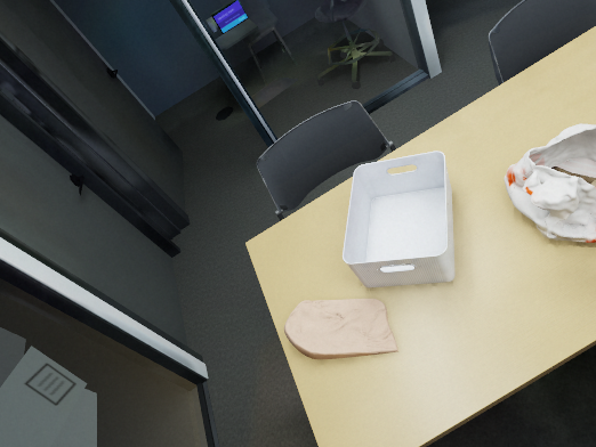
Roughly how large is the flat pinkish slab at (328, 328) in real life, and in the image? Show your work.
Physical size ≈ 30.9 cm
Opposite edges: (284, 330), (390, 327)
Size in pixels = sqrt((390 - 284)^2 + (330 - 327)^2) = 106 px
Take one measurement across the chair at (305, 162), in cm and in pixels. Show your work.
Physical size ≈ 47.7 cm
Opposite edges: (266, 186), (373, 121)
Size in pixels = sqrt((373 - 266)^2 + (186 - 121)^2) = 125 px
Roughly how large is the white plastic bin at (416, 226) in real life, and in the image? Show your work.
Physical size ≈ 31.3 cm
Opposite edges: (347, 223), (453, 215)
Size in pixels = sqrt((453 - 347)^2 + (223 - 215)^2) = 106 px
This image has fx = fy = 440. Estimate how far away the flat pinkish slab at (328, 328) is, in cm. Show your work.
Depth = focal length * physical size / size in pixels = 440 * 30.9 / 106 = 128.3 cm
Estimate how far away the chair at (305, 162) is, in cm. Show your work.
Depth = focal length * physical size / size in pixels = 440 * 47.7 / 125 = 167.9 cm
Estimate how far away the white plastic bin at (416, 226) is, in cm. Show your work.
Depth = focal length * physical size / size in pixels = 440 * 31.3 / 106 = 129.9 cm
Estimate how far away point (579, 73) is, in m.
1.539
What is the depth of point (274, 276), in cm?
152.0
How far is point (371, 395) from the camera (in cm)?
115.0
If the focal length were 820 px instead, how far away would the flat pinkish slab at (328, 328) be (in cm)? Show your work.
Depth = focal length * physical size / size in pixels = 820 * 30.9 / 106 = 239.0 cm
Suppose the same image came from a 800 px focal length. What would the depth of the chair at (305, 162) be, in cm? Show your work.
Depth = focal length * physical size / size in pixels = 800 * 47.7 / 125 = 305.3 cm
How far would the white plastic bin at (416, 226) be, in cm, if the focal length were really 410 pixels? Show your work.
Depth = focal length * physical size / size in pixels = 410 * 31.3 / 106 = 121.1 cm
